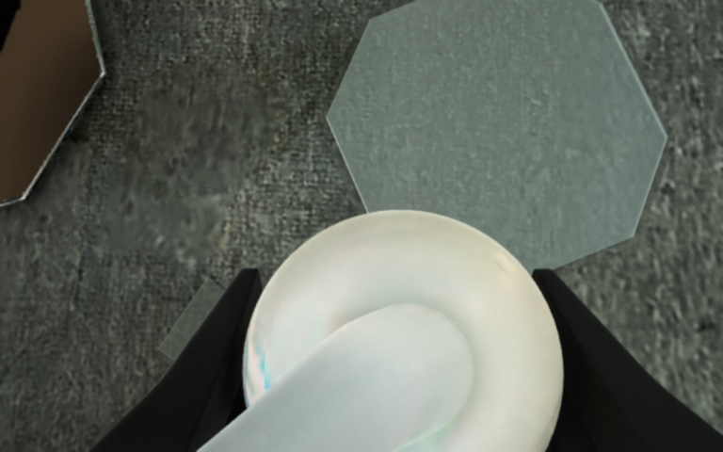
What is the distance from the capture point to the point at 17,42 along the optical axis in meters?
0.32

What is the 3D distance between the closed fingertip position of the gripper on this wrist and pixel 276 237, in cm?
18.8

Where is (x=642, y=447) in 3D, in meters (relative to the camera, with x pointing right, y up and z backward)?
(0.032, -0.025, -0.075)

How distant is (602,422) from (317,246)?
4.4 centimetres

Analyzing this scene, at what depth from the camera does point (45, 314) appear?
0.30 m

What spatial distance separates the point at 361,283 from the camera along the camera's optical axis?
86 millimetres

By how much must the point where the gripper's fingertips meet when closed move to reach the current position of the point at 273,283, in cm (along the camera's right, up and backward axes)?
(-1.8, 0.4, 2.8)

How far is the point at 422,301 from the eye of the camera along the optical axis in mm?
85

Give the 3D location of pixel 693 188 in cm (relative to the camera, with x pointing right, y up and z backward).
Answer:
(15.2, 1.7, -30.4)

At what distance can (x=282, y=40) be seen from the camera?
32.1cm

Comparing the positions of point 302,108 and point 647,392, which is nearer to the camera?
point 647,392

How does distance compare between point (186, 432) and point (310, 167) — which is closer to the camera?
point (186, 432)

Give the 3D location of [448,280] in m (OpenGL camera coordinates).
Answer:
(0.011, -0.007, -0.087)

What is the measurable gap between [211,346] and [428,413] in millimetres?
38

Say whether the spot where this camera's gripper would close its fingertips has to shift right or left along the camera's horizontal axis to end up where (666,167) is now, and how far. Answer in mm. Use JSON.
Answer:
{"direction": "right", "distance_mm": 135}

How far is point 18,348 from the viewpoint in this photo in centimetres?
29.6

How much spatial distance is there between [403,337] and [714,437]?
0.04 meters

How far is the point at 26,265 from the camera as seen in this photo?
11.92 inches

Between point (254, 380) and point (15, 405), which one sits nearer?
point (254, 380)

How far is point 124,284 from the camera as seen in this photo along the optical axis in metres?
0.30

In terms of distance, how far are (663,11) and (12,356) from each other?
1.122ft

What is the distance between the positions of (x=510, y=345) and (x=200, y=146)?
25.1cm

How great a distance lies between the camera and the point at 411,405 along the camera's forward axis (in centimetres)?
6.2

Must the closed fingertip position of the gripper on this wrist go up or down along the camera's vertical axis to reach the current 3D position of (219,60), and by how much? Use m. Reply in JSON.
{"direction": "up", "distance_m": 0.091}
